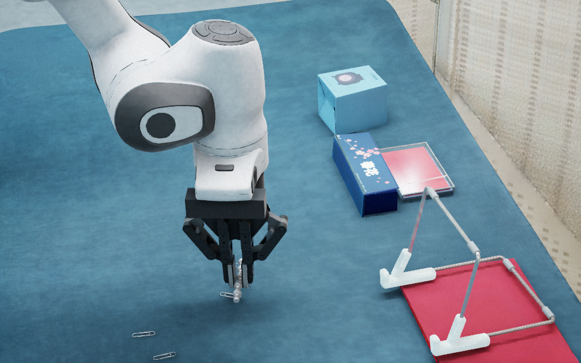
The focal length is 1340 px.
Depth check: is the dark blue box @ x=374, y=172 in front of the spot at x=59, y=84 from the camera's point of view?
yes
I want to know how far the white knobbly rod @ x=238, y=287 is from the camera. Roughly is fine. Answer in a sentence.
From where the picture was taken, the white knobbly rod @ x=238, y=287 is about 166 centimeters away.
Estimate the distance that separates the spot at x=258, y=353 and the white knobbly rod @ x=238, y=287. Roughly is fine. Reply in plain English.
Straight-line distance, the spot at x=258, y=353 to the white knobbly rod @ x=238, y=287: 10 centimeters.
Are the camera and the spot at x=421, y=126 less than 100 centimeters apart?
no
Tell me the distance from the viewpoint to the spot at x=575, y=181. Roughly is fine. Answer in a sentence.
In camera coordinates, the spot at x=575, y=181 has a depth of 222 centimeters.
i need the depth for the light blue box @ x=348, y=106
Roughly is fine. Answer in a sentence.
From the lens, the light blue box @ x=348, y=106 is about 200 centimeters away.
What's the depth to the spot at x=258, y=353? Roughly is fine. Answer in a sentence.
The spot at x=258, y=353 appears at a camera distance of 160 centimeters.
